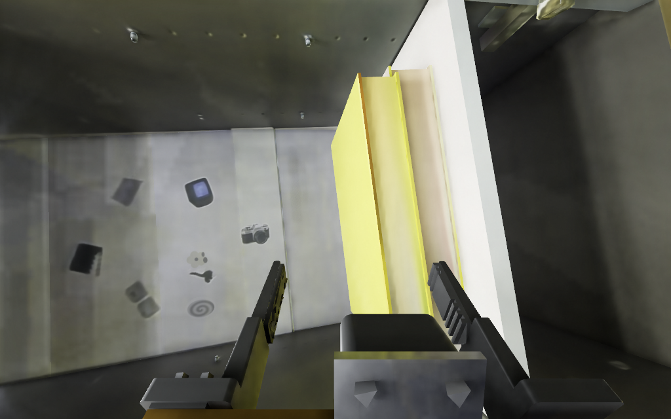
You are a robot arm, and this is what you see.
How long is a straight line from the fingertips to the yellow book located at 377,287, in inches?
3.3
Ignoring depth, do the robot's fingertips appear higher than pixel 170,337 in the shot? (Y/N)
Y.
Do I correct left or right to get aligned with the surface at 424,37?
right
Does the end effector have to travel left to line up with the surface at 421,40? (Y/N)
N.
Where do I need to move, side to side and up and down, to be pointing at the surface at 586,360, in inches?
10.0 right, 6.7 down
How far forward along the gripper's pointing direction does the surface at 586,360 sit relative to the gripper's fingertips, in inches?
1.5
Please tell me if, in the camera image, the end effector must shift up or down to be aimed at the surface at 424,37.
up
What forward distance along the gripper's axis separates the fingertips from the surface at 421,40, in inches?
7.7
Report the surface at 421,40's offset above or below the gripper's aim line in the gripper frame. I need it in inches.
4.8 up
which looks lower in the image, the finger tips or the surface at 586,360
The surface at 586,360.
